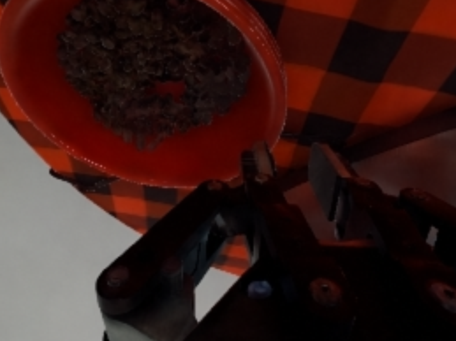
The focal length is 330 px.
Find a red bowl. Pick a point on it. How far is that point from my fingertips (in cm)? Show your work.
Where the fingertips would meet: pixel (289, 159), depth ≈ 17.0 cm
Red bowl: pixel (34, 0), depth ≈ 15.0 cm
Ahead = object depth − fingertip depth = 15.0 − 17.0 = -2.0 cm
Right of the fingertips ≈ -12.1 cm
Down from the fingertips ≈ -7.5 cm
Total distance = √(ahead² + right² + down²) = √((-2.0)² + (-12.1)² + (-7.5)²) = 14.4 cm
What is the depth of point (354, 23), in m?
0.202
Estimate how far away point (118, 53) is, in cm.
20.6
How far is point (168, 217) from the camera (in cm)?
10.1
